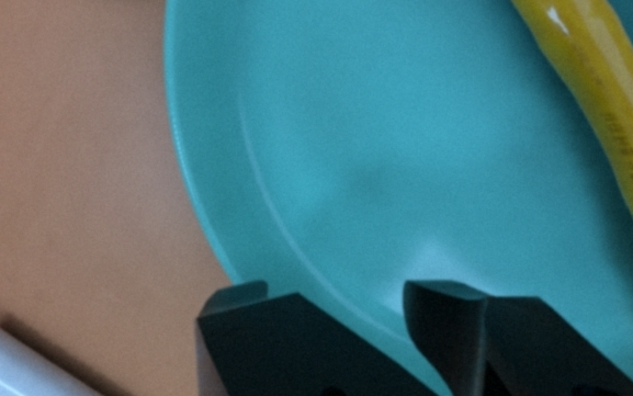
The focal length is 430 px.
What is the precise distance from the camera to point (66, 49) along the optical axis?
0.461ft

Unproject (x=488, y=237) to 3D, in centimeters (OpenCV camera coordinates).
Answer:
(4.6, 1.0, 12.0)

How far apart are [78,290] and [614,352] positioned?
17.4cm

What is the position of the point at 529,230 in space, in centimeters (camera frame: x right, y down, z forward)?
(5.6, 0.9, 11.9)

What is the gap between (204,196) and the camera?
102mm

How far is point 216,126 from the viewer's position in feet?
0.354

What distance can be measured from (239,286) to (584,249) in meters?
0.093

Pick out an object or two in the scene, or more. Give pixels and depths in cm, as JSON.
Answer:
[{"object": "red-capped white marker", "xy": [12, 365], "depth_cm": 15.2}]

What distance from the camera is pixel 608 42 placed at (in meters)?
0.091

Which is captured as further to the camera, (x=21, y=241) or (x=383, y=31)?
(x=21, y=241)

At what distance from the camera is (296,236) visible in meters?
0.122

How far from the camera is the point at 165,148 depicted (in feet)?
0.479

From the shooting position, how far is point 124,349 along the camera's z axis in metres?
0.165

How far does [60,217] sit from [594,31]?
168mm

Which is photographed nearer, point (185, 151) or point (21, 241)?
point (185, 151)

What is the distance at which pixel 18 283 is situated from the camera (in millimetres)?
162

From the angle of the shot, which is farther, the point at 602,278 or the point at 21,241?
the point at 21,241

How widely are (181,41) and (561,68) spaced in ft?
0.276
